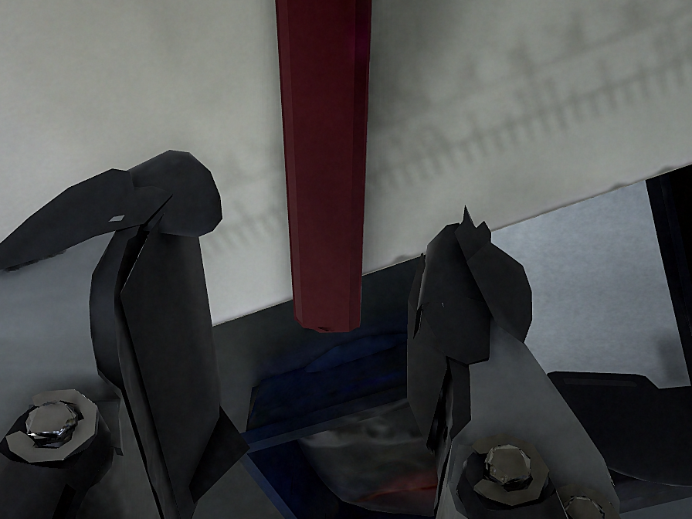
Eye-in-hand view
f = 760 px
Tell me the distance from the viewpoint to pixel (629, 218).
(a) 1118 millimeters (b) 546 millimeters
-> (b) 546 millimeters
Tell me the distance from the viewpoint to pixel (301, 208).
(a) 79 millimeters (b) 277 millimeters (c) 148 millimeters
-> (c) 148 millimeters
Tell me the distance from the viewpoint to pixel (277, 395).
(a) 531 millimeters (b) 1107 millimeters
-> (b) 1107 millimeters
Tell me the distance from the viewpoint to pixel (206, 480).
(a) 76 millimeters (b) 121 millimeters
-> (b) 121 millimeters
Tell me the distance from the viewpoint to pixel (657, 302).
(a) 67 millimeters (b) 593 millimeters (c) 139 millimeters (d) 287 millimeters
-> (b) 593 millimeters
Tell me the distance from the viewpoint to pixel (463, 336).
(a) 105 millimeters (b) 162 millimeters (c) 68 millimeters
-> (a) 105 millimeters
